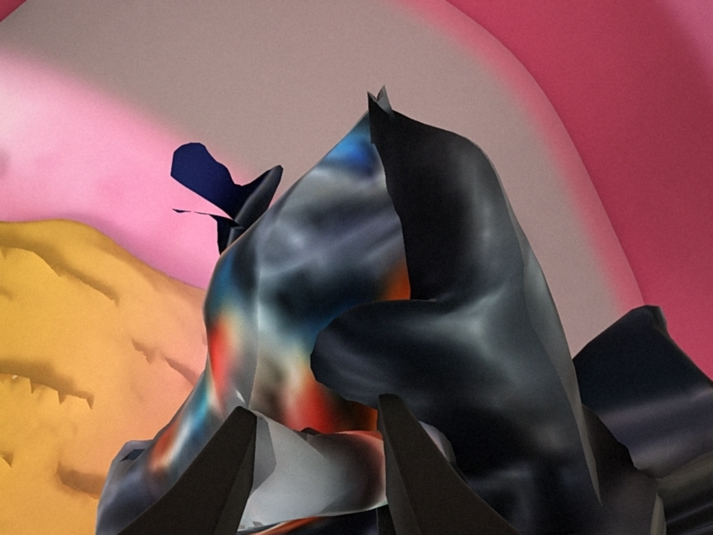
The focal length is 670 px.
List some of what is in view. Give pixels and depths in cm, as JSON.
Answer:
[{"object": "navy blue garment", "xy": [209, 184], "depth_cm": 27.7}]

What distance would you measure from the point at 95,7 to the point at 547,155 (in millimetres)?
191

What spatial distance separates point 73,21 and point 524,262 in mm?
220

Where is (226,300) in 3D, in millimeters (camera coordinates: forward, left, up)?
(118, 23, -6)

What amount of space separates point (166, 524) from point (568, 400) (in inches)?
2.72

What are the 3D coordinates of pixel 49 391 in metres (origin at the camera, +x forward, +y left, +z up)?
(0.282, 0.130, -0.052)

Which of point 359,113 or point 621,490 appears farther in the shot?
point 359,113

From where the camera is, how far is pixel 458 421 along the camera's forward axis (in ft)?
0.357

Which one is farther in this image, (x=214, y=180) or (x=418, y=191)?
(x=214, y=180)

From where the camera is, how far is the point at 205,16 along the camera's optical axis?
25.9 cm

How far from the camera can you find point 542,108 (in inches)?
10.91

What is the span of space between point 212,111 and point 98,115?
45 millimetres

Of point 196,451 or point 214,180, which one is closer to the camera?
point 196,451

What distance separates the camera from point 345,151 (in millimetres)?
113

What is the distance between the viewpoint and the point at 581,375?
0.154 m

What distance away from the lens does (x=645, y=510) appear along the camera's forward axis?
0.401 feet

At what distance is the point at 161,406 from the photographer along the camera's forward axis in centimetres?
28.2

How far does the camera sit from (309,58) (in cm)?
26.6
